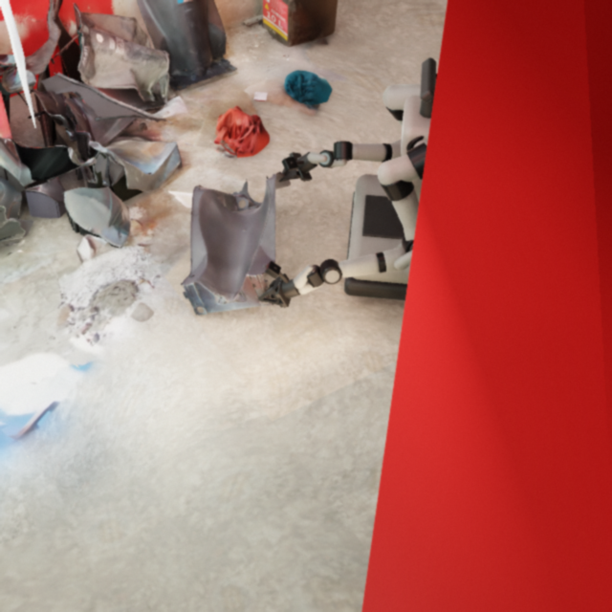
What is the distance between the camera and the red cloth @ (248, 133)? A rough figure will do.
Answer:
About 14 ft from the camera.
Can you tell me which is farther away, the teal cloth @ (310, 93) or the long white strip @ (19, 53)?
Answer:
The teal cloth is farther.
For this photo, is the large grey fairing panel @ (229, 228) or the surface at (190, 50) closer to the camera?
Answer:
The large grey fairing panel @ (229, 228).
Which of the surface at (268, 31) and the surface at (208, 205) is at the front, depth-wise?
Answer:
The surface at (208, 205) is nearer the lens.
